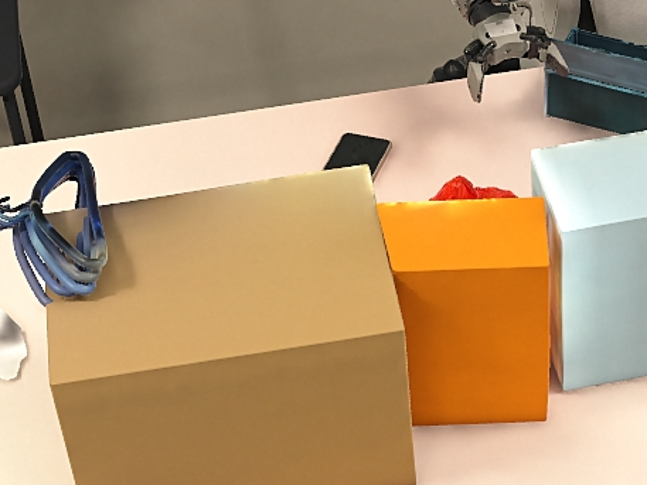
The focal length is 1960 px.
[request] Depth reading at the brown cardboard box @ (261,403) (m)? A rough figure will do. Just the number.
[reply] 2.3
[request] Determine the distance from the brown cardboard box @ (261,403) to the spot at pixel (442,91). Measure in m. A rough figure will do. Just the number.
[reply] 0.9
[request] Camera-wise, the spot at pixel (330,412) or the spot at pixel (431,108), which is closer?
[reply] spot at pixel (330,412)
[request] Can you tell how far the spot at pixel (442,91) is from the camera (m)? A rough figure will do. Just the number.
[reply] 3.0
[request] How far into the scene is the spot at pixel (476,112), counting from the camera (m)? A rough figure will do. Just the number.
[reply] 2.9
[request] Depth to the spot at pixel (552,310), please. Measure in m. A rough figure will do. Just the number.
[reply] 2.5
